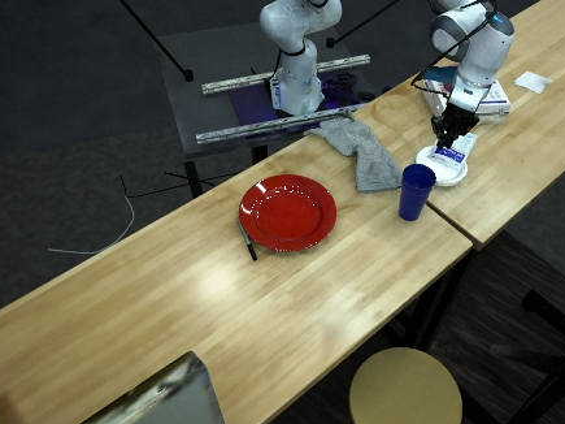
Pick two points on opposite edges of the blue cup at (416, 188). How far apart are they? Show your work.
True span ≈ 16.0 cm
Edges: (413, 221), (420, 163)
Span in the image = √((420 - 413)² + (221 - 163)²) = 58 px
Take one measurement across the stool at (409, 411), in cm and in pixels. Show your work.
True span ≈ 31.9 cm
Edges: (348, 399), (460, 421)
Span in the image = √((460 - 348)² + (421 - 399)²) = 114 px
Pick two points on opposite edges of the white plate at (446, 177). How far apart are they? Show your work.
True span ≈ 15.5 cm
Edges: (415, 156), (463, 179)
Span in the image = √((463 - 415)² + (179 - 156)²) = 53 px
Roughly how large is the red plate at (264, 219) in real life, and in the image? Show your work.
True span ≈ 25.8 cm
Edges: (238, 212), (336, 212)
Span in the image = 336 - 238 = 98 px
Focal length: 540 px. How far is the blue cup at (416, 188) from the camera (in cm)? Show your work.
Distance from the camera = focal length · true span / span in the image = 540 · 16.0 / 58 = 149.0 cm
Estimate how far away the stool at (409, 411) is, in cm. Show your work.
Distance from the camera = focal length · true span / span in the image = 540 · 31.9 / 114 = 151.1 cm
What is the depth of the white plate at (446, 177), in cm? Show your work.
Distance from the camera = focal length · true span / span in the image = 540 · 15.5 / 53 = 157.9 cm
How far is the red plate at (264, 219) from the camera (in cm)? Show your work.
Distance from the camera = focal length · true span / span in the image = 540 · 25.8 / 98 = 142.2 cm
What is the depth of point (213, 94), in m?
1.943
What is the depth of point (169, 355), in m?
1.207
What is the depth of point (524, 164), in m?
1.659
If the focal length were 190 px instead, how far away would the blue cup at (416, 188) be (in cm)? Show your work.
Distance from the camera = focal length · true span / span in the image = 190 · 16.0 / 58 = 52.4 cm
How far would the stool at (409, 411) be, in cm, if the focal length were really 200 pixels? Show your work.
Distance from the camera = focal length · true span / span in the image = 200 · 31.9 / 114 = 56.0 cm
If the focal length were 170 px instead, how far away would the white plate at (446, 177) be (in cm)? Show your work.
Distance from the camera = focal length · true span / span in the image = 170 · 15.5 / 53 = 49.7 cm
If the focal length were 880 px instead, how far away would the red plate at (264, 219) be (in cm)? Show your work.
Distance from the camera = focal length · true span / span in the image = 880 · 25.8 / 98 = 231.7 cm
